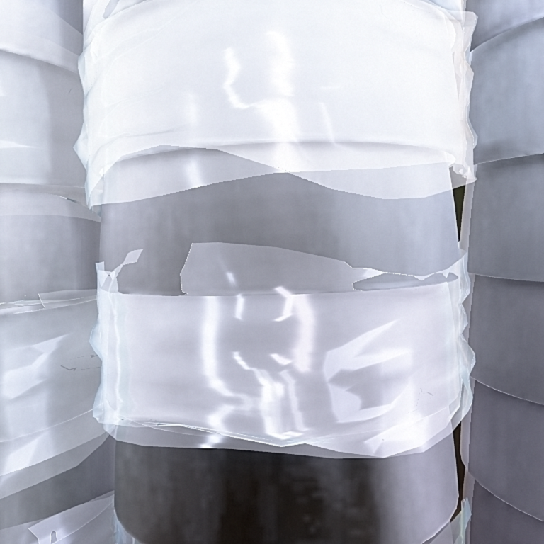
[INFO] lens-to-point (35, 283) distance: 158 mm
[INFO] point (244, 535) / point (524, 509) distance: 90 mm
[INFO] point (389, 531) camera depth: 143 mm
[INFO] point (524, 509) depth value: 167 mm
